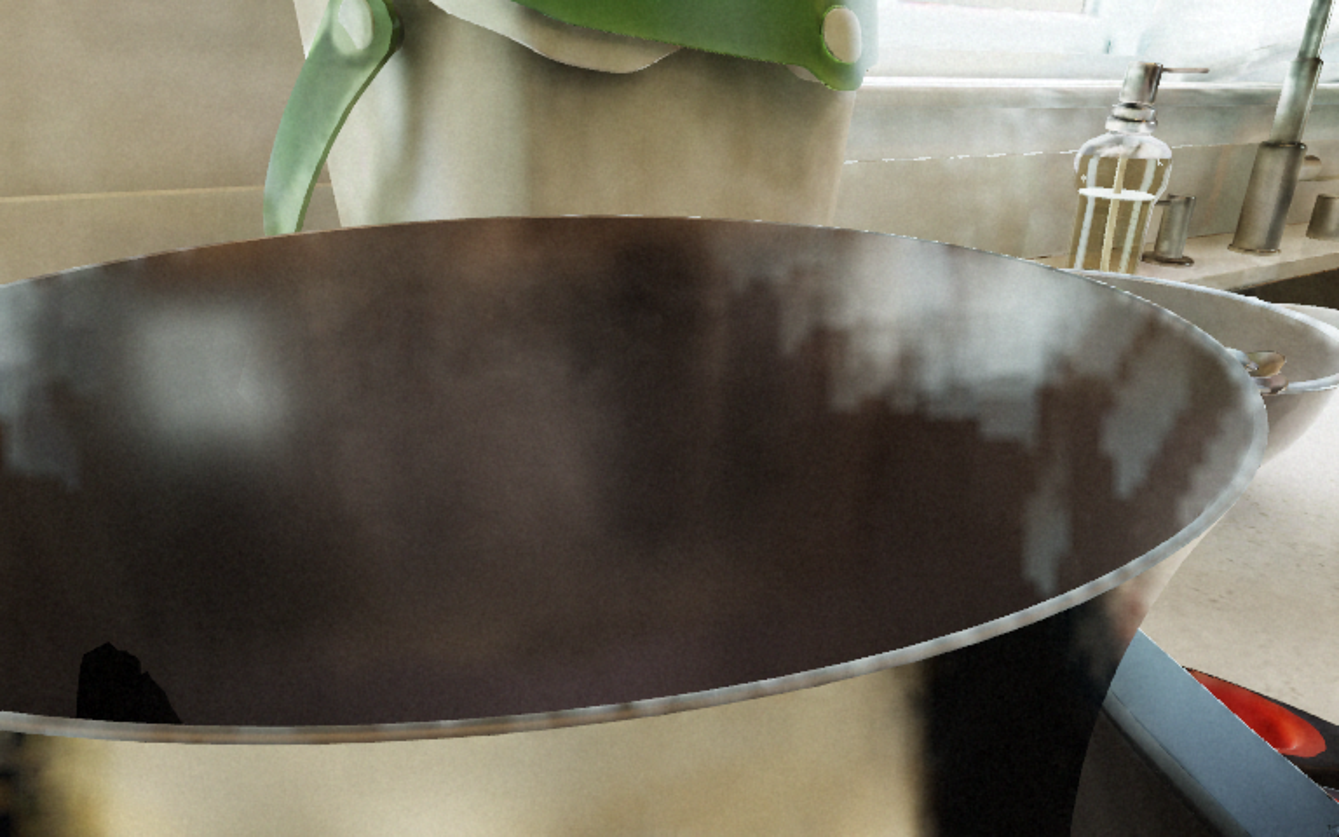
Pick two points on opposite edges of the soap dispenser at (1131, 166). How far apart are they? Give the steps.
Real size ~ 7.5 cm
Edge pixels: (1080, 148), (1168, 179)
Apparent size = sqrt((1168 - 1080)**2 + (179 - 148)**2) = 93 px
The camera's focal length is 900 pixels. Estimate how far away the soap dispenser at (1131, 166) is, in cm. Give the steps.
Distance from the camera = focal length * real size / apparent size = 900 * 7.5 / 93 = 72.6 cm
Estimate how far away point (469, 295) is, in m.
0.09
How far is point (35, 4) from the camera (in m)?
0.47
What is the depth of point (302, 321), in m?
0.08
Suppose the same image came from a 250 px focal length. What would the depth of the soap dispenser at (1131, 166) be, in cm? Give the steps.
Distance from the camera = focal length * real size / apparent size = 250 * 7.5 / 93 = 20.2 cm
